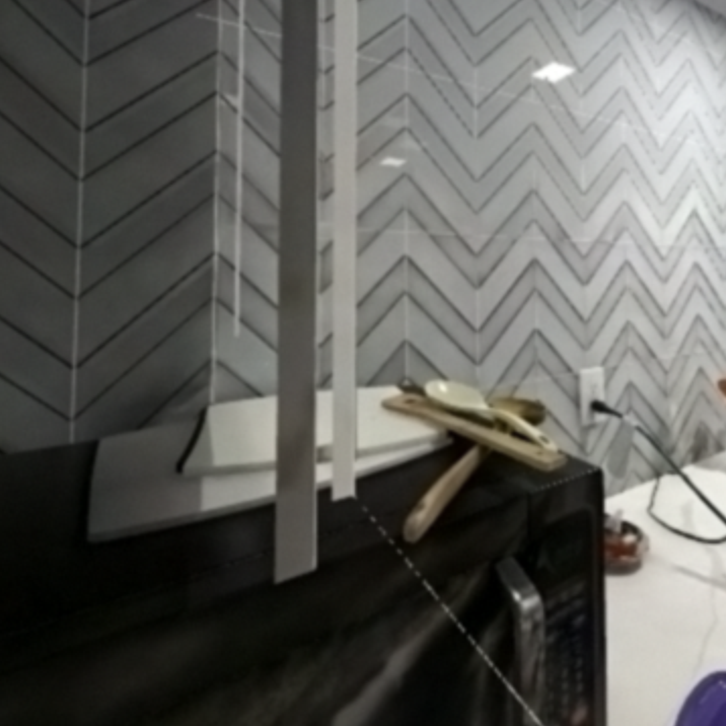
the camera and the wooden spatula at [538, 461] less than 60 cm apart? Yes
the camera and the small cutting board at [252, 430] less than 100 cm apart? Yes
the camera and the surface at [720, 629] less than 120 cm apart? Yes
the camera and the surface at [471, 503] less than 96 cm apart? Yes
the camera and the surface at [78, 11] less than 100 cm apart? Yes
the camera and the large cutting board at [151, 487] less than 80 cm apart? Yes
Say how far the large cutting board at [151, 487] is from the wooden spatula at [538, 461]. 32.8 cm
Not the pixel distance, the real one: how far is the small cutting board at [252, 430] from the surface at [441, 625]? 28.2 cm
